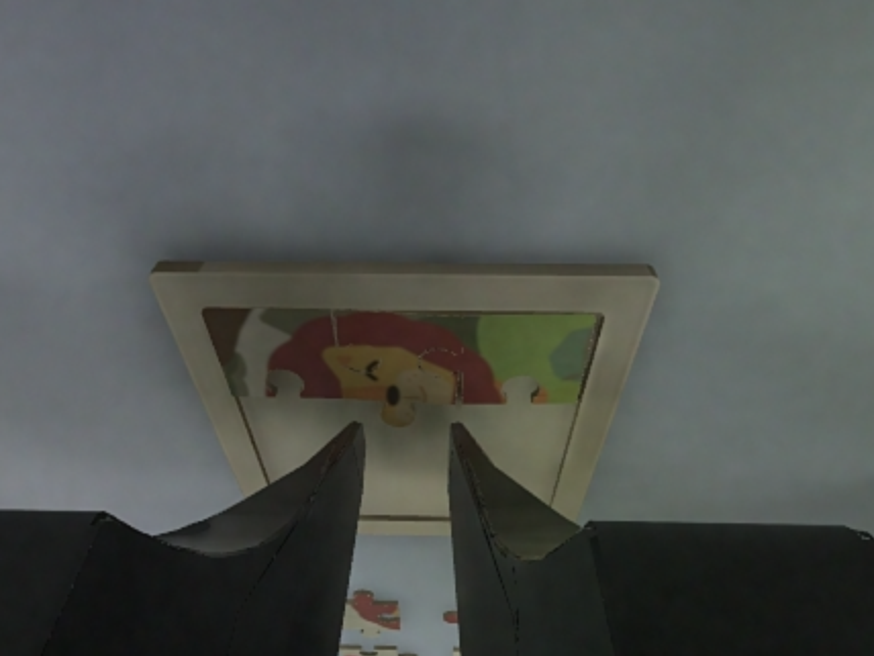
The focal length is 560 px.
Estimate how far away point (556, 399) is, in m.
0.145
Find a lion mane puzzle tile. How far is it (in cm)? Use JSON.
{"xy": [280, 346], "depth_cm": 13.4}
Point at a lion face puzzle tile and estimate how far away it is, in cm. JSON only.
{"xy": [401, 366], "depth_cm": 13.8}
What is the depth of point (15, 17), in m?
0.091
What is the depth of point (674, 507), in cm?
19.0
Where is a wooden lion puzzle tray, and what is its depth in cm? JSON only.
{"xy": [260, 440], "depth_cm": 16.5}
